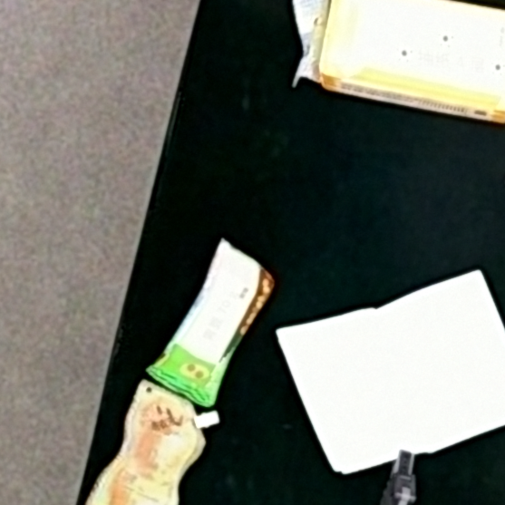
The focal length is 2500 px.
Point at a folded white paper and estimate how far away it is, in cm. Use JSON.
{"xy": [429, 380], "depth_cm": 334.9}
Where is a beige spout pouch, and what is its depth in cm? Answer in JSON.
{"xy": [160, 415], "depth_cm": 334.8}
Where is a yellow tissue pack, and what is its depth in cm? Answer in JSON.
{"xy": [373, 44], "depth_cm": 337.1}
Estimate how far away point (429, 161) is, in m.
3.43
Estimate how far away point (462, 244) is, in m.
3.42
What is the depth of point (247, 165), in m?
3.41
